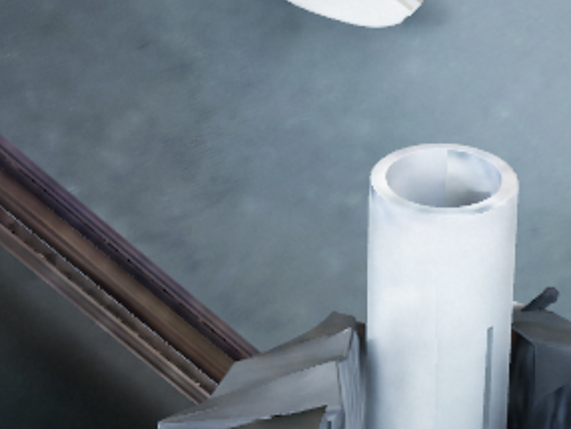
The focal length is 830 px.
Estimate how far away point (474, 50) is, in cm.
23.8
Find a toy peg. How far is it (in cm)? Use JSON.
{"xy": [444, 426], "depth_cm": 8.2}
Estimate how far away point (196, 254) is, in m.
0.284
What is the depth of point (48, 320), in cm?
28.2
